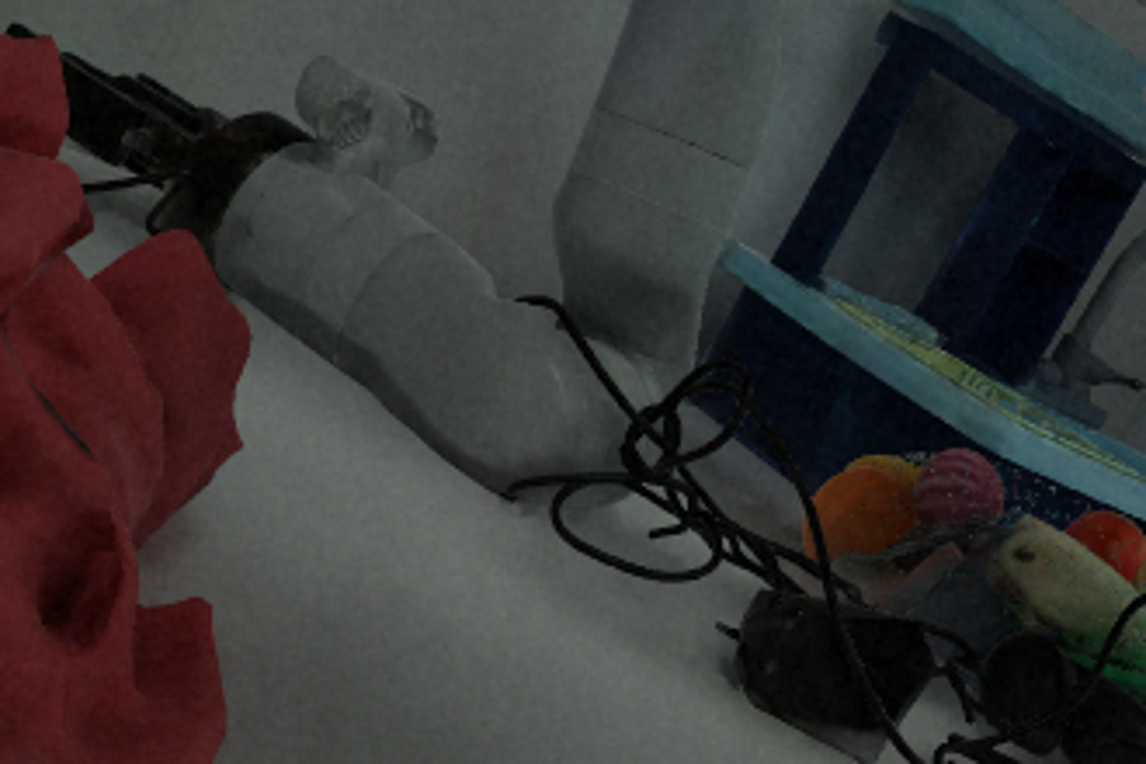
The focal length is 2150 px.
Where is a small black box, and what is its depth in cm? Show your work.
Position in the image: (793, 658)
Endpoints: (754, 705), (848, 663)
Size in the image = √((848 - 754)² + (705 - 663)²) = 103 px
True size ≈ 3.7 cm
Depth = focal length · true size / size in the image = 2150 · 3.7 / 103 = 77.2 cm
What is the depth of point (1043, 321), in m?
1.479
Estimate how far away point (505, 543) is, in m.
0.788
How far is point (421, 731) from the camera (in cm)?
55.9
